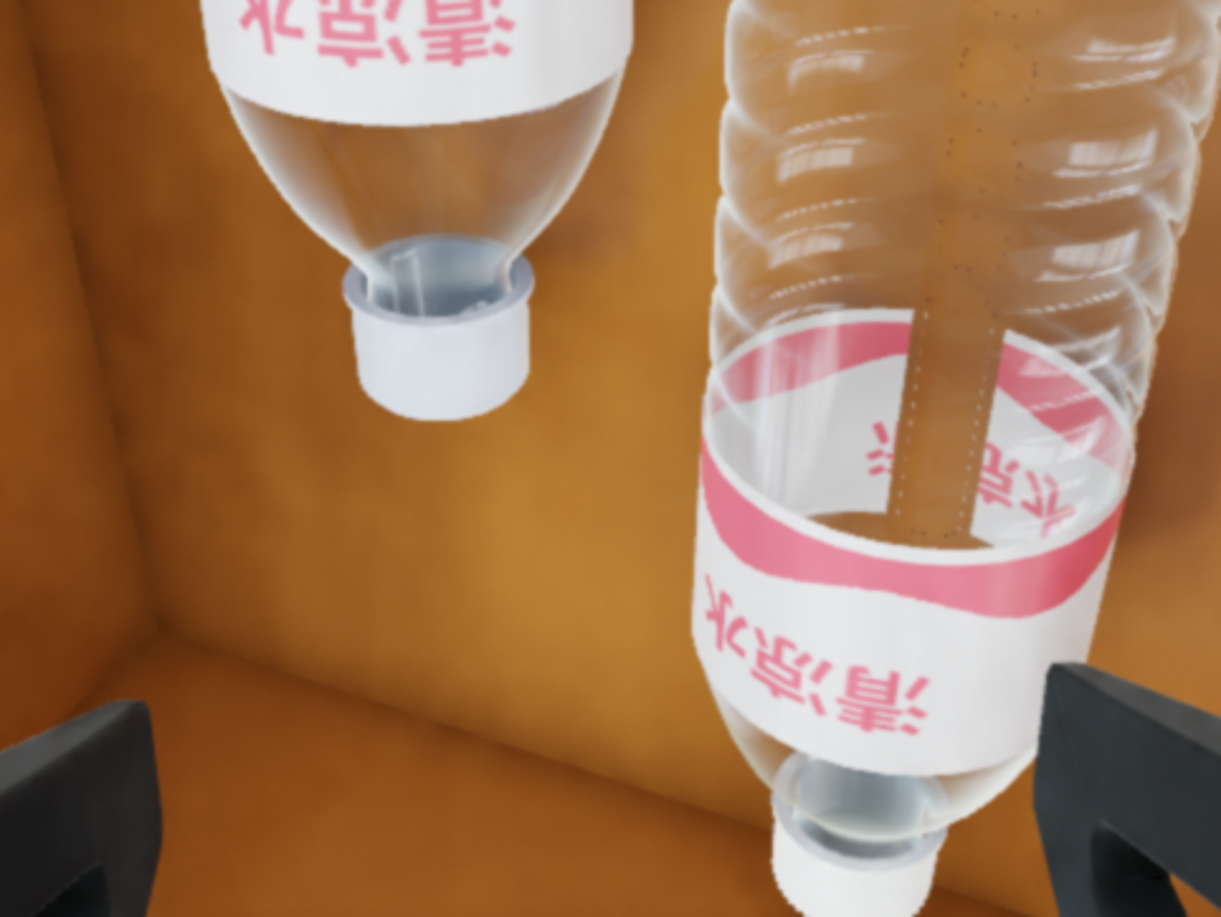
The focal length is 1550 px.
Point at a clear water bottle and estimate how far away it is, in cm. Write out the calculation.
Pixel: (877, 621)
Opposite edges: (709, 322), (1157, 347)
Size in pixels = √((1157 - 709)² + (347 - 322)²) = 449 px
Real size ≈ 6.2 cm
Depth = focal length × real size / size in pixels = 1550 × 6.2 / 449 = 21.4 cm
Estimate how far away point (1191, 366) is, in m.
0.256
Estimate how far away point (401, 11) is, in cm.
21.0
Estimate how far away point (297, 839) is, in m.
0.352
